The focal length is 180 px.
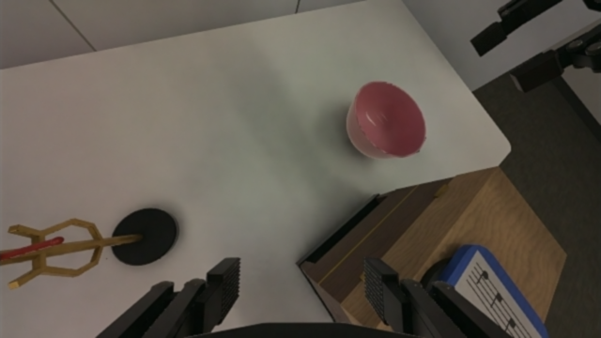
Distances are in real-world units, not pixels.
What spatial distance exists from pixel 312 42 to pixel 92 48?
1.316ft

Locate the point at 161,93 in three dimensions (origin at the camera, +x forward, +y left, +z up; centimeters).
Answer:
(30.0, 23.1, 12.5)

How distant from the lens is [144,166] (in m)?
0.266

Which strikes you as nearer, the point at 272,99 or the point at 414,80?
the point at 272,99

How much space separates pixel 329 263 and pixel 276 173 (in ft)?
0.542

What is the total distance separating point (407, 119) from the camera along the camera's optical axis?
0.363m

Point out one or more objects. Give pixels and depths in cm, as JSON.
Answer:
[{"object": "pink bowl", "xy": [379, 134], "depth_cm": 38.9}, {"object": "music stand", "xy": [146, 225], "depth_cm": 23.4}]

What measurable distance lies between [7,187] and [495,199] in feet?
1.763

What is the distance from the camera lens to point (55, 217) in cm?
22.5

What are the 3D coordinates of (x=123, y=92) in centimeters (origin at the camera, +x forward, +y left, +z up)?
(28.5, 27.8, 12.0)

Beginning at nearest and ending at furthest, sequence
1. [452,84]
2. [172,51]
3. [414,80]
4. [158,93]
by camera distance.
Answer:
[158,93] < [172,51] < [414,80] < [452,84]

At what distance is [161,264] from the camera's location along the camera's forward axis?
24.1cm

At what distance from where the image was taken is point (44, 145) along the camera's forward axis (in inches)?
9.47

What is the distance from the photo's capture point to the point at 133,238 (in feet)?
0.697

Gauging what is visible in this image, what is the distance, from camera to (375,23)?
51.4 cm

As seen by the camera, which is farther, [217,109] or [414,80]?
[414,80]

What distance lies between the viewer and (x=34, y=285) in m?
0.205

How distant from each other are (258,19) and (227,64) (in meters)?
0.158
